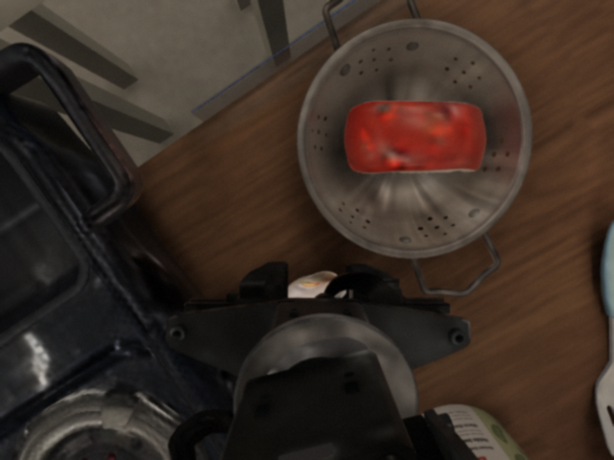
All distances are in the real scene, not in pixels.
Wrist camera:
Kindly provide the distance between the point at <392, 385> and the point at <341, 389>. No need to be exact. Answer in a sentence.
That's roughly 2 centimetres.
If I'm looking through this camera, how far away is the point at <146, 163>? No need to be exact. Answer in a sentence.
The depth is 21 centimetres.
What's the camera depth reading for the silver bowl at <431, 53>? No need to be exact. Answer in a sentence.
The depth is 18 centimetres.
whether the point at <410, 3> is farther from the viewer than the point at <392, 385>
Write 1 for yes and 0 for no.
1
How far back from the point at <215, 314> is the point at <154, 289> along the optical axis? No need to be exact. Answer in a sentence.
The point at <154, 289> is 4 centimetres farther back.
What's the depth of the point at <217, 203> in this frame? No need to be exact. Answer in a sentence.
Its depth is about 21 centimetres.
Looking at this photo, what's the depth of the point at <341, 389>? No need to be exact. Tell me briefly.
7 centimetres or so.
